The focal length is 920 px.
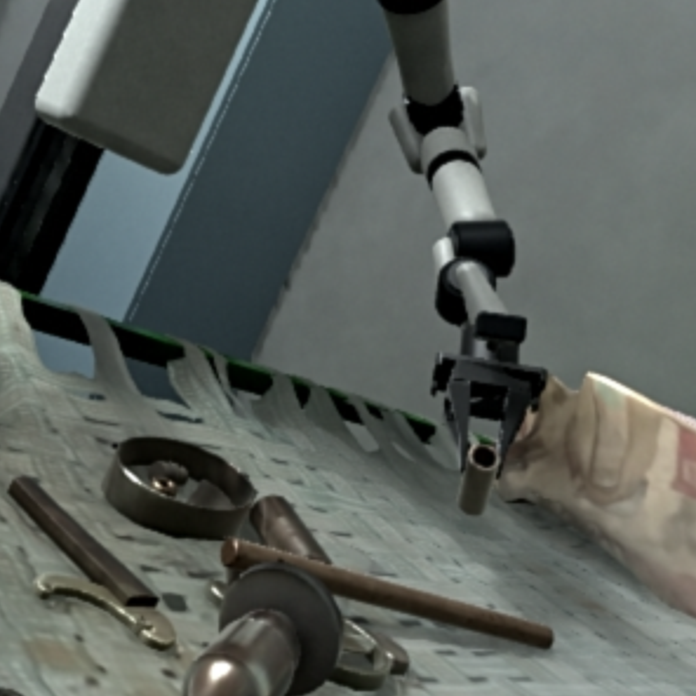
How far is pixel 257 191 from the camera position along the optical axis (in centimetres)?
241.7

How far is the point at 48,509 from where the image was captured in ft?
1.968

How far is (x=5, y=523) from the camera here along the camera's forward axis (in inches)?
22.83

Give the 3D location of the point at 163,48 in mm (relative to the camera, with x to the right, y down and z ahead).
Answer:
(-190, -312, 909)

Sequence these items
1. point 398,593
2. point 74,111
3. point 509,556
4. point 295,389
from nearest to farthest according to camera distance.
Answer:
point 398,593, point 74,111, point 509,556, point 295,389

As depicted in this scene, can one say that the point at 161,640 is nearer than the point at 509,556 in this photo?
Yes

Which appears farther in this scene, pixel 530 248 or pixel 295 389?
pixel 530 248

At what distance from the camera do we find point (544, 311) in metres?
2.084

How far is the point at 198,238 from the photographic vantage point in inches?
92.48

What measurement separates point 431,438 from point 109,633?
0.944 m

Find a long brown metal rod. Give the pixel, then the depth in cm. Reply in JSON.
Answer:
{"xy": [379, 593], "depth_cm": 72.5}

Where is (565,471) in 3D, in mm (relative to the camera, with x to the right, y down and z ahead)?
(283, 158, 1322)

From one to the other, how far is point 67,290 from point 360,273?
0.826 metres

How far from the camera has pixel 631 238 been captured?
1991 mm

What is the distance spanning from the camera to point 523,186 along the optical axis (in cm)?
218.7

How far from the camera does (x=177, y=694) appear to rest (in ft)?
1.638

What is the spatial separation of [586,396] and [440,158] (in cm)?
39.6

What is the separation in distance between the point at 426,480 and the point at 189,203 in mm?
1286
